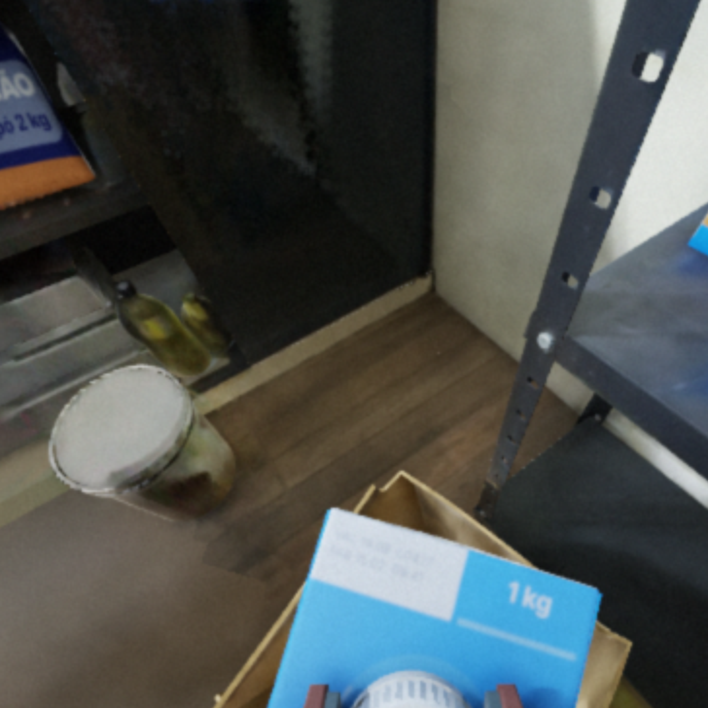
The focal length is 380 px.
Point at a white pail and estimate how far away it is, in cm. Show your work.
Position in the image: (156, 450)
Edge pixels: (127, 503), (170, 371)
Apparent size = sqrt((170 - 127)^2 + (503 - 371)^2) = 139 px
True size: about 20.2 cm
Depth = focal length * true size / apparent size = 380 * 20.2 / 139 = 55.2 cm
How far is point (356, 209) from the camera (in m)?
0.693
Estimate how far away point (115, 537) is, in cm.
67.7
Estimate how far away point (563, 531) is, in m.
0.576
